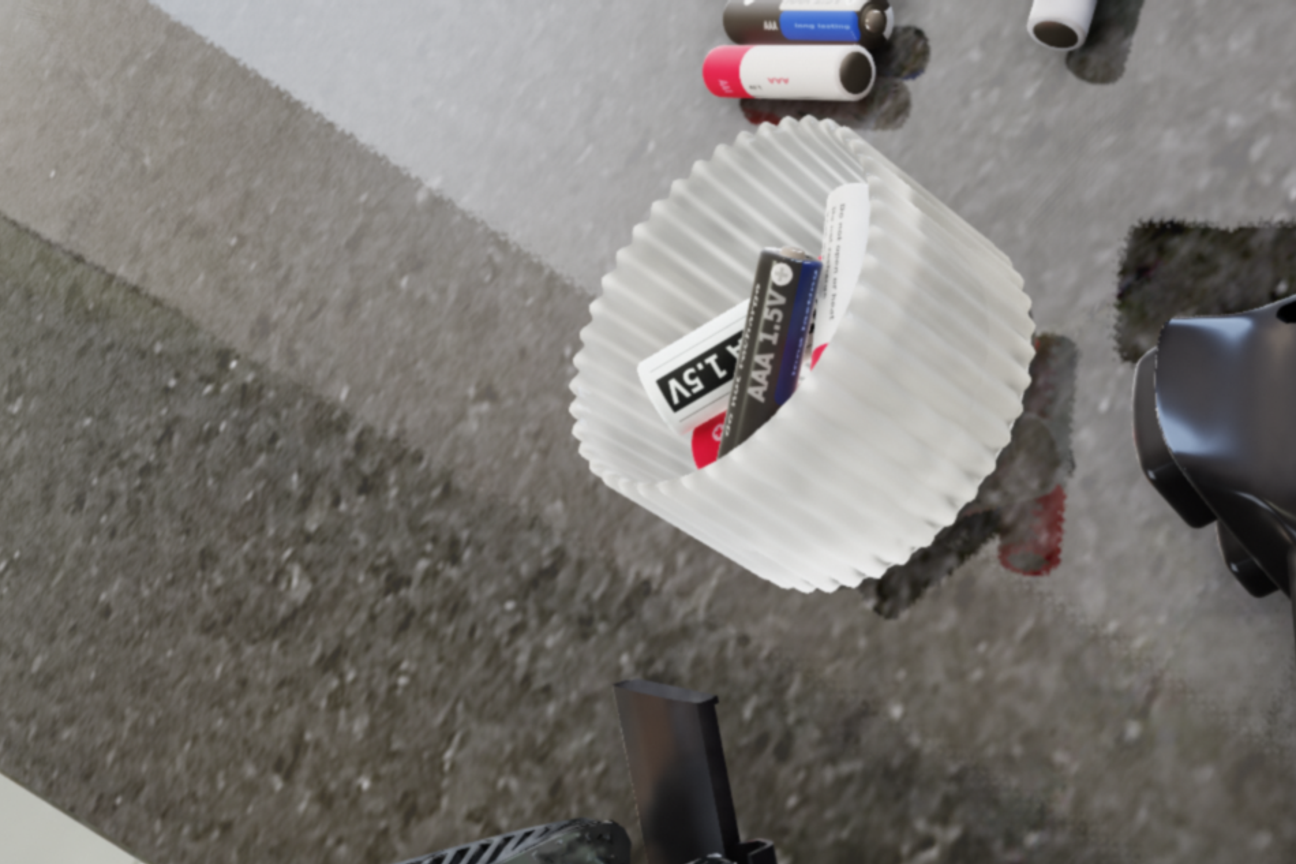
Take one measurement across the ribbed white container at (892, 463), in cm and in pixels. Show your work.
Actual size ≈ 6.5 cm
Edges: (676, 526), (933, 196)
Size in pixels = √((933 − 676)² + (526 − 196)²) = 418 px
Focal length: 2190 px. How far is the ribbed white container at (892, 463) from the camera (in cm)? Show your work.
Distance = focal length × actual size ÷ size in pixels = 2190 × 6.5 ÷ 418 = 34.1 cm
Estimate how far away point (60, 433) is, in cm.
62.3
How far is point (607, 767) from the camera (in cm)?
38.0
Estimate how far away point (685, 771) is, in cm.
28.7
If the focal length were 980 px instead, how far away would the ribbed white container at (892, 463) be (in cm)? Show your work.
Distance = focal length × actual size ÷ size in pixels = 980 × 6.5 ÷ 418 = 15.2 cm
